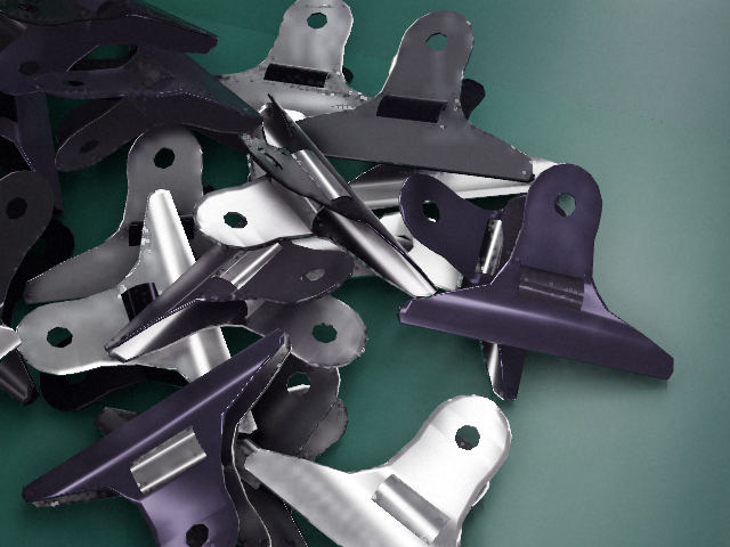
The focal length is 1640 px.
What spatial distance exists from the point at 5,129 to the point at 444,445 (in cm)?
15.1

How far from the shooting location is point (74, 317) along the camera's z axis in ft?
1.283

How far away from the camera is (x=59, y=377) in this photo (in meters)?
0.404

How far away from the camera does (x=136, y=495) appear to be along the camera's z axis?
37.0 cm

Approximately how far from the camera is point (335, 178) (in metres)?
0.403

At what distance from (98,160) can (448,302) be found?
10.0cm

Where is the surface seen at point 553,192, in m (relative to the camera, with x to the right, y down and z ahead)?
(0.047, -0.020, 0.409)

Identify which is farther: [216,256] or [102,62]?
[102,62]

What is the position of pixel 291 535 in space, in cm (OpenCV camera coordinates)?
(-1.7, 6.0, 37.3)

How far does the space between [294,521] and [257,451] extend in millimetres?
18

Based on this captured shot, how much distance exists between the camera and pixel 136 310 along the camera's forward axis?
39.3cm

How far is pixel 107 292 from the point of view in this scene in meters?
0.397

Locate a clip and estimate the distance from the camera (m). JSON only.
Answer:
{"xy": [315, 207], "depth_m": 0.393}

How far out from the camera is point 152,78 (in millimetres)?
428

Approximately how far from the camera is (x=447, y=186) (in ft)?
1.442

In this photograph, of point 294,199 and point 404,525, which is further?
point 294,199

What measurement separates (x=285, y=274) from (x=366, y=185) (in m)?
0.057

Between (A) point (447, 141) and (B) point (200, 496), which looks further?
(A) point (447, 141)
